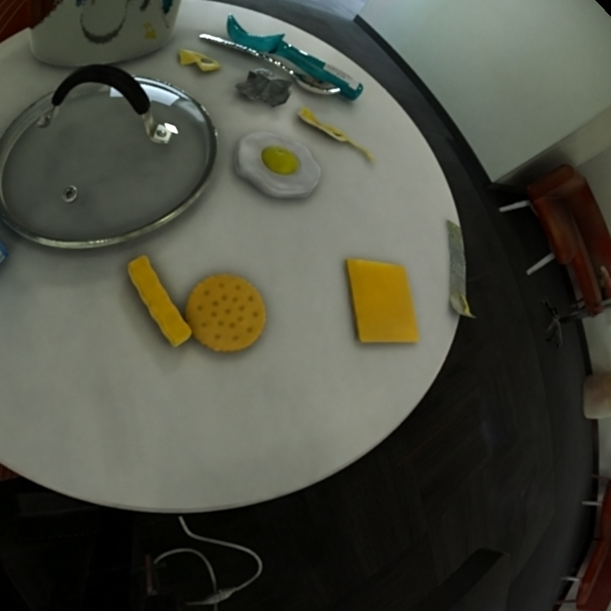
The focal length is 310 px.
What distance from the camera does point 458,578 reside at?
0.11 m

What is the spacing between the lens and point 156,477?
0.14m

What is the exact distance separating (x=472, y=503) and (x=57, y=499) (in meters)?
1.76

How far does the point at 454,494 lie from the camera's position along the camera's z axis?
3.849 ft

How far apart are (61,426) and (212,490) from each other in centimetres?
9.0

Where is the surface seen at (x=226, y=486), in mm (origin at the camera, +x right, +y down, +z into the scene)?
(-42, 102, 151)

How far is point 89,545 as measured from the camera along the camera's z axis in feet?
1.74

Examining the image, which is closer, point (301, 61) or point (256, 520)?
point (301, 61)

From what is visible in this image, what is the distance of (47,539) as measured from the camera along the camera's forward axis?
1.542ft

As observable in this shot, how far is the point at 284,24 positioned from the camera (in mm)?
343

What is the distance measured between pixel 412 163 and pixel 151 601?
45.1 cm

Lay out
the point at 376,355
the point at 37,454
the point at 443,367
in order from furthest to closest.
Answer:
1. the point at 443,367
2. the point at 376,355
3. the point at 37,454

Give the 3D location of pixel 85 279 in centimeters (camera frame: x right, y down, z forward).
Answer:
(-12.4, -1.7, 14.6)

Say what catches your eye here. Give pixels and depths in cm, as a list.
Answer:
- toy fried egg [287, 172]: 22.4 cm
- yellow toy cheese slice [393, 300]: 24.4 cm
- steel pot [140, 22]: 16.8 cm
- round toy cracker [235, 314]: 17.8 cm
- glass pot lid [93, 177]: 13.9 cm

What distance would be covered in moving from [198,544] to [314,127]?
1002 millimetres

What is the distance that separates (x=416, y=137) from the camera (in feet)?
1.22

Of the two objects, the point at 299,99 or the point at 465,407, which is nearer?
the point at 299,99

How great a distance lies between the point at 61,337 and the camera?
0.13m
